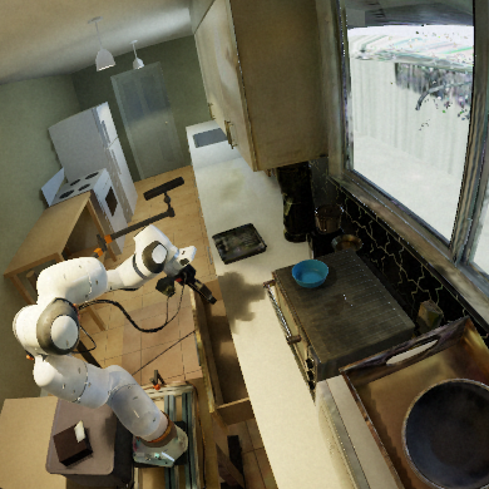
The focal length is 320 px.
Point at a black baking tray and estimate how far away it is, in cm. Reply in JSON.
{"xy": [235, 240], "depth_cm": 175.2}
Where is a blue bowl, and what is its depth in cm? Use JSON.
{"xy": [305, 273], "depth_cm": 106.5}
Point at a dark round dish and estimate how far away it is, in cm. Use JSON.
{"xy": [449, 431], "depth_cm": 53.5}
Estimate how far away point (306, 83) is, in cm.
116.7
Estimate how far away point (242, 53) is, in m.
1.022
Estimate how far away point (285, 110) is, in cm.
122.1
